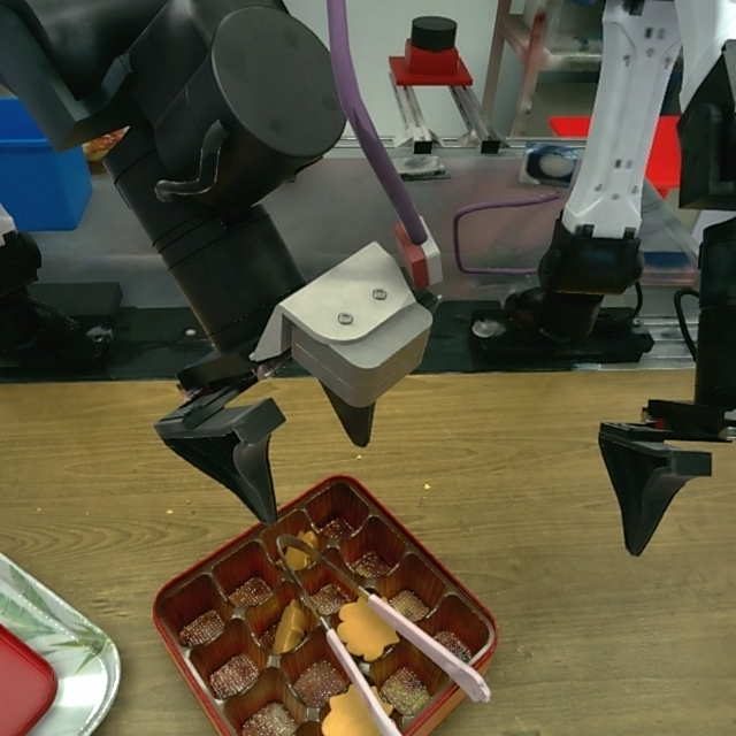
1. How much distance separates the camera from the point at 183,1?
[1] 16.7 inches
[2] 8.3 inches
[3] 33.7 inches
[4] 4.1 inches
2
2. How far is the red box near 170,650 from where the picture was taken?
[1] 7.8 inches
[2] 1.7 inches
[3] 3.6 inches
[4] 16.8 inches
4
3. Give the range difference of the point at 529,734 relative to the point at 270,232.
[1] 5.7 inches
[2] 2.9 inches
[3] 11.1 inches
[4] 21.7 inches
1
